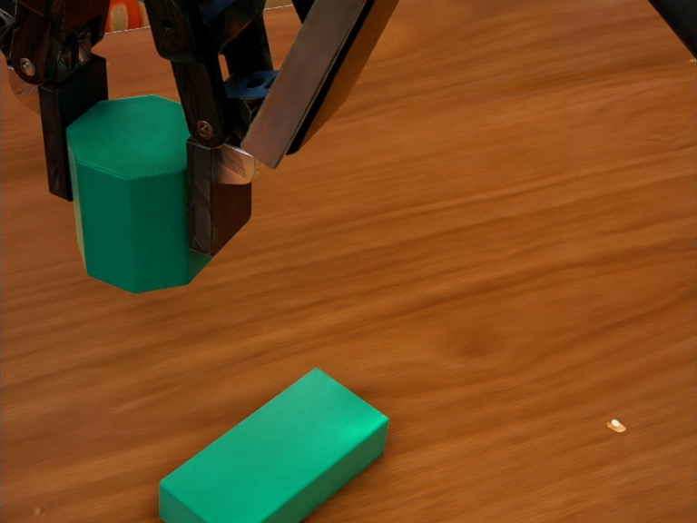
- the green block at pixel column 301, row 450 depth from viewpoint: 341 mm.
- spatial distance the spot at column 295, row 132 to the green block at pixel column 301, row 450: 93 mm.
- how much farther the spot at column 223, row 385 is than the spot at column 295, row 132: 84 mm.
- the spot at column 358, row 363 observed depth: 390 mm.
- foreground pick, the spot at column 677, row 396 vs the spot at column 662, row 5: The spot at column 662, row 5.
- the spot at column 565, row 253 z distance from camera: 440 mm.
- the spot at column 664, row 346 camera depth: 407 mm.
